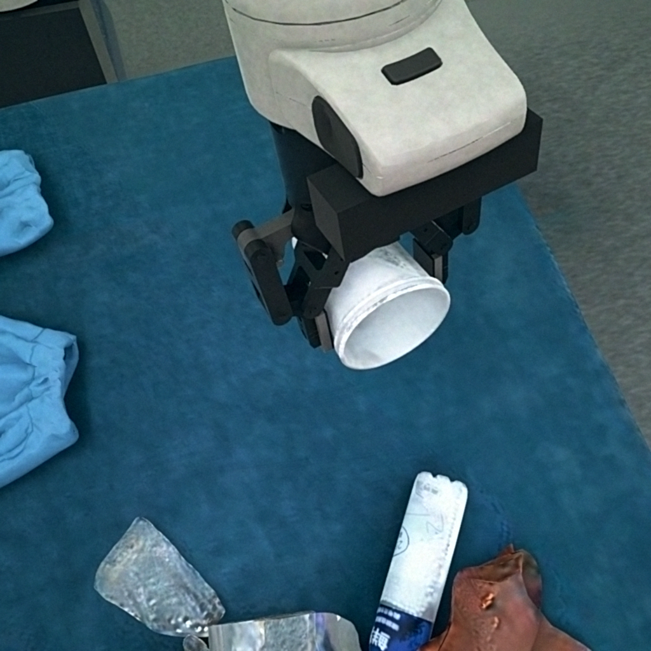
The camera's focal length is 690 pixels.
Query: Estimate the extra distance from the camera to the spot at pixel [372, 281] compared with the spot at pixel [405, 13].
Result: ~14.1 centimetres.
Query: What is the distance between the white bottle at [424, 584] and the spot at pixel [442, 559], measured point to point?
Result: ~2.2 centimetres.
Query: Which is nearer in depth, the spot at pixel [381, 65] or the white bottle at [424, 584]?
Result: The spot at pixel [381, 65].
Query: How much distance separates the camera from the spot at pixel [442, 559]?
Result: ~52.2 centimetres.
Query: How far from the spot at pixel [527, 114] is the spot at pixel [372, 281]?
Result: ~14.2 centimetres.
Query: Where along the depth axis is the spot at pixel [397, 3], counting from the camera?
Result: ~24.2 centimetres.
